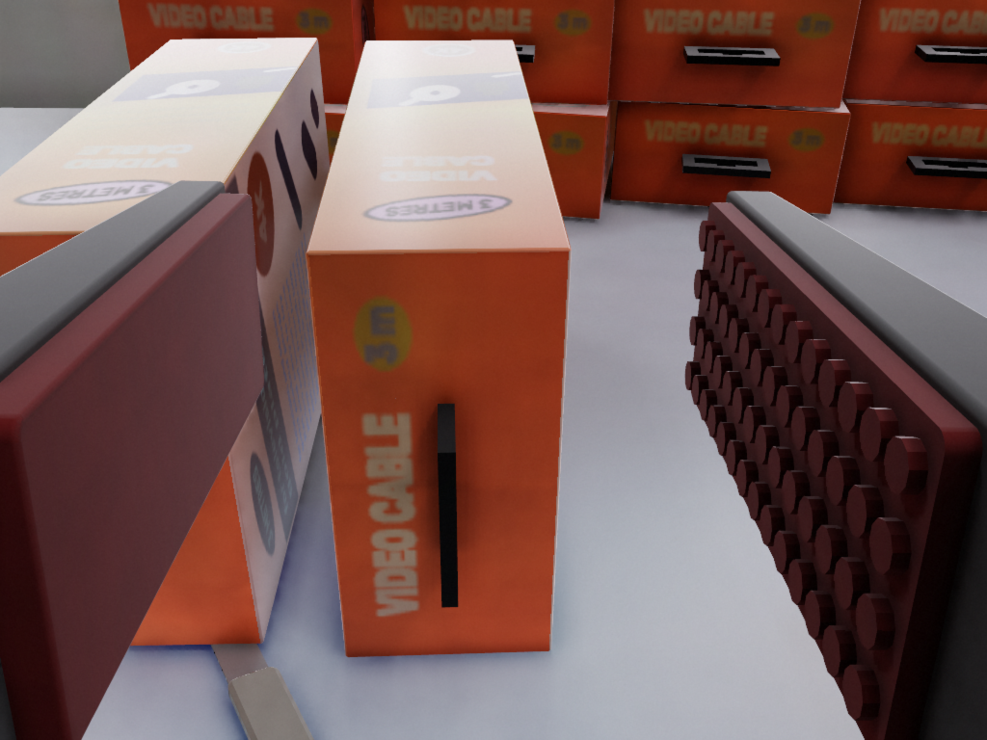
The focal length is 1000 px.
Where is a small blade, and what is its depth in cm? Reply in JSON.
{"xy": [255, 712], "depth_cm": 20.1}
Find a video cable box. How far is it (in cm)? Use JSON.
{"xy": [451, 202], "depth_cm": 19.0}
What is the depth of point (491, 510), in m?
0.20
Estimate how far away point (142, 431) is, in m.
0.07
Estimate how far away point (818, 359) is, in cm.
6.7
